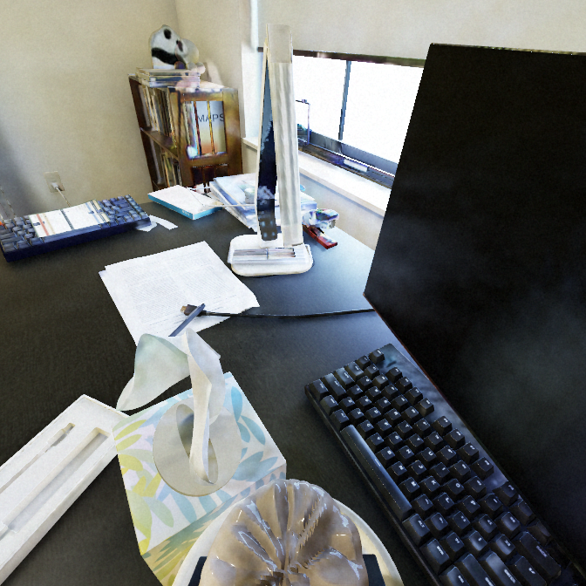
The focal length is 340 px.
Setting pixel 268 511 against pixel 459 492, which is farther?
pixel 459 492

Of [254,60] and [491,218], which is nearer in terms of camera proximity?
[491,218]

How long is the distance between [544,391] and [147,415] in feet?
1.08

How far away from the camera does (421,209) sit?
1.202ft

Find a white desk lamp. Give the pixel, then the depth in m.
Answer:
(275, 119), 0.580 m

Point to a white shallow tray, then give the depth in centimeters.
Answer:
[39,496], 36.6 centimeters

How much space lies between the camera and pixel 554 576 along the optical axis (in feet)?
0.94

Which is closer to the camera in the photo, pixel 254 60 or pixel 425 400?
pixel 425 400

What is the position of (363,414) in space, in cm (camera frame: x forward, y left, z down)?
(41.6, -8.9, 15.0)

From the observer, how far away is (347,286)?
69.8cm

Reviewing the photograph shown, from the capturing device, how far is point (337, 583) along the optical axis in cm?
9.0

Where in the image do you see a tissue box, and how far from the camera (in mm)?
[187,480], 259 mm

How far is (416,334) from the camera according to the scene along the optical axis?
0.40m

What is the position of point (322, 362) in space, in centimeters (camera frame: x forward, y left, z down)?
(53.0, -4.9, 10.9)

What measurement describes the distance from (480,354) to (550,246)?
0.383 feet

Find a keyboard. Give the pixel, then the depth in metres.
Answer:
(17, 231), 0.767 metres

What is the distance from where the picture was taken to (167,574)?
10.17 inches

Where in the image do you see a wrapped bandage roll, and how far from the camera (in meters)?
(288, 537), 0.099 meters

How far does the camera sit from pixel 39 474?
1.223 ft

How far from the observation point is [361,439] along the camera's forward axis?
392 millimetres

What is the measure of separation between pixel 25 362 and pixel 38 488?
0.735ft

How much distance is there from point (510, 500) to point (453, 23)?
84.4 centimetres
